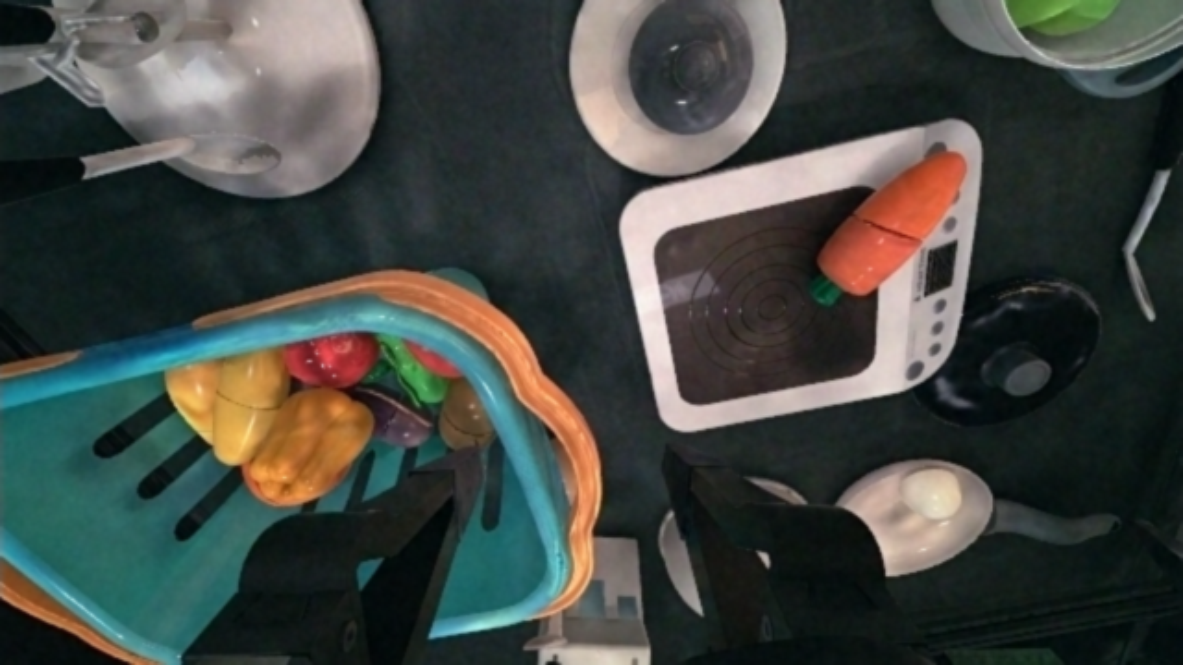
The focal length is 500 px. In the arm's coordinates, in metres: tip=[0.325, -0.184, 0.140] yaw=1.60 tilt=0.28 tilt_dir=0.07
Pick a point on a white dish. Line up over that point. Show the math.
White dish: at (675, 152)
Going straight down, the gripper lands at: (578, 285)
Gap right in the picture ~ 0.050 m
Gap up in the picture ~ 0.077 m
Picture right, in the arm's axes = (cos(yaw), sin(yaw)) = (cos(1.60), sin(1.60)) = (-0.029, 1.000)
Picture up, in the arm's axes = (-sin(yaw), cos(yaw)) = (-1.000, -0.029)
Move = gap right * picture right + gap up * picture up = 0.050 * (-0.029, 1.000) + 0.077 * (-1.000, -0.029) = (-0.078, 0.048) m
New position = tip + move = (0.325, -0.184) + (-0.078, 0.048) = (0.247, -0.136) m
Length of the move = sqrt((-0.078)**2 + 0.048**2) = 0.092 m
Already lined up (within 0.02 m)? 0.092 >= 0.02, so no
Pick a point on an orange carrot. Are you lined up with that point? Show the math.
Orange carrot: at (864, 241)
Going straight down, the gripper lands at: (578, 285)
Gap right in the picture ~ 0.127 m
Gap up in the picture ~ 0.048 m
Picture right, in the arm's axes = (cos(yaw), sin(yaw)) = (cos(1.60), sin(1.60)) = (-0.029, 1.000)
Picture up, in the arm's axes = (-sin(yaw), cos(yaw)) = (-1.000, -0.029)
Move = gap right * picture right + gap up * picture up = 0.127 * (-0.029, 1.000) + 0.048 * (-1.000, -0.029) = (-0.052, 0.126) m
New position = tip + move = (0.325, -0.184) + (-0.052, 0.126) = (0.273, -0.058) m
Length of the move = sqrt((-0.052)**2 + 0.126**2) = 0.136 m
Lined up (within 0.02 m)? 0.136 >= 0.02, so no
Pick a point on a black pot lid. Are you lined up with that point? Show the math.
Black pot lid: at (1052, 337)
Going straight down, the gripper lands at: (578, 285)
Gap right in the picture ~ 0.287 m
Gap up in the picture ~ -0.029 m
Picture right, in the arm's axes = (cos(yaw), sin(yaw)) = (cos(1.60), sin(1.60)) = (-0.029, 1.000)
Picture up, in the arm's axes = (-sin(yaw), cos(yaw)) = (-1.000, -0.029)
Move = gap right * picture right + gap up * picture up = 0.287 * (-0.029, 1.000) + (-0.029) * (-1.000, -0.029) = (0.021, 0.288) m
New position = tip + move = (0.325, -0.184) + (0.021, 0.288) = (0.346, 0.104) m
Length of the move = sqrt(0.021**2 + 0.288**2) = 0.289 m
Lined up (within 0.02 m)? 0.289 >= 0.02, so no
